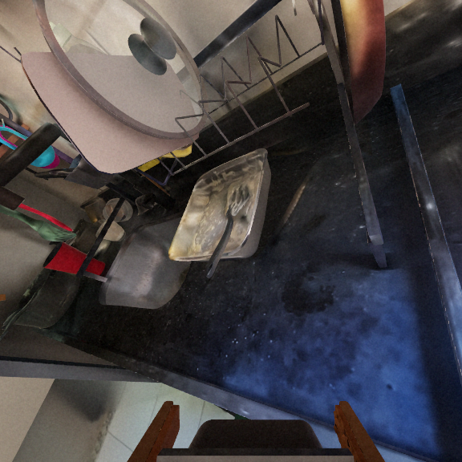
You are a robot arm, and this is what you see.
What left-right shift would put the TCP in line with the black wire dish rack at pixel (373,228), in centimetres?
right 11.1 centimeters
Work out where to send the fingers, relative to themselves, to reach pixel (111,123). Answer in centimetres.
left 17.5 centimeters / up 21.3 centimeters / forward 16.5 centimeters
What depth does the camera see the black wire dish rack at pixel (373,228) at, in centimetres?
~20.9 centimeters
For alignment with pixel (85,120), would you move the gripper left or right?
left
